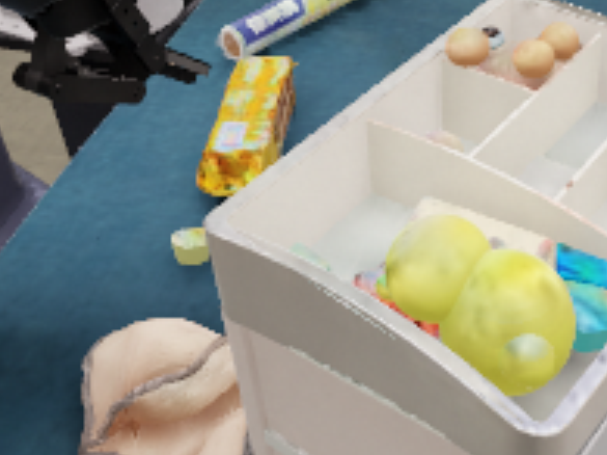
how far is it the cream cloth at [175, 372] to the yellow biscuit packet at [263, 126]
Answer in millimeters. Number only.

240

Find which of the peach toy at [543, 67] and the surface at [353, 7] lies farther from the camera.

surface at [353, 7]

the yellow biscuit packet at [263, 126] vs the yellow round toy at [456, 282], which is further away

yellow biscuit packet

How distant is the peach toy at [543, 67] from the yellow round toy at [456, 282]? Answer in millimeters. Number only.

135

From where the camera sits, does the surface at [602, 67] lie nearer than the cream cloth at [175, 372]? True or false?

true

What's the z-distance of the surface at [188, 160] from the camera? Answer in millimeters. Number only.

776

